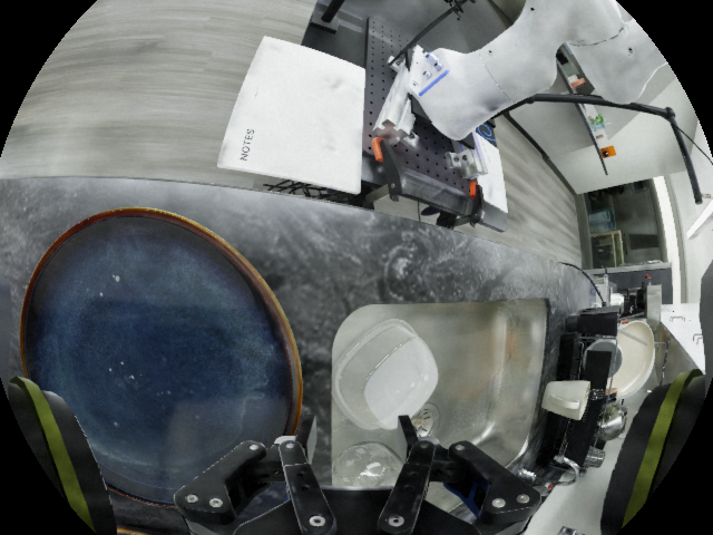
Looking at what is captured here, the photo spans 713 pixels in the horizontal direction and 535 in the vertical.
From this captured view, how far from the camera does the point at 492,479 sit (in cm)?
6.9

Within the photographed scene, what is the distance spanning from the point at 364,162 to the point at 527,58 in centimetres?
30.6

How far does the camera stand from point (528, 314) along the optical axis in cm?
50.7

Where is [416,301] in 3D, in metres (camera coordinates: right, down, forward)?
(0.060, 0.034, 0.251)

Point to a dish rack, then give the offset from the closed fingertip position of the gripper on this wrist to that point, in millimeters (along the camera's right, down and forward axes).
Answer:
(578,433), offset (577, 322, 234)

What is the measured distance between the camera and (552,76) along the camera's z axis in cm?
21.8

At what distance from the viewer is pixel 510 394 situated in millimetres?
509

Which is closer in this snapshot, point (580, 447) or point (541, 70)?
point (541, 70)

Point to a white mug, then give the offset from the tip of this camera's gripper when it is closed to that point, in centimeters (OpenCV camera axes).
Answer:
(565, 402), offset (43.8, 17.7, 20.7)

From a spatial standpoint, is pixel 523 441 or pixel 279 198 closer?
pixel 279 198

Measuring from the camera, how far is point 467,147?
0.46m

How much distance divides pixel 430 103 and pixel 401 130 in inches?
3.49

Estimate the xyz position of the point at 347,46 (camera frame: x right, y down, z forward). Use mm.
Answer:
(-19, -454, 390)

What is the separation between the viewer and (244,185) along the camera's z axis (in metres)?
0.98

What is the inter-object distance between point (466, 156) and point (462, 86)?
0.541ft

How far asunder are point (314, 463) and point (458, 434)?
470 millimetres

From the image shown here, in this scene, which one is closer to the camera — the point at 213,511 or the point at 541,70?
the point at 213,511

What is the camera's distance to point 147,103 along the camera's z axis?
0.73m

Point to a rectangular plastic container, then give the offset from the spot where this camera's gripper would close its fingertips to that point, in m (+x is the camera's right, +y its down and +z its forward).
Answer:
(373, 386), offset (0.023, 0.054, 0.171)

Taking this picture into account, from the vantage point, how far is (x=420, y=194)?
440 millimetres
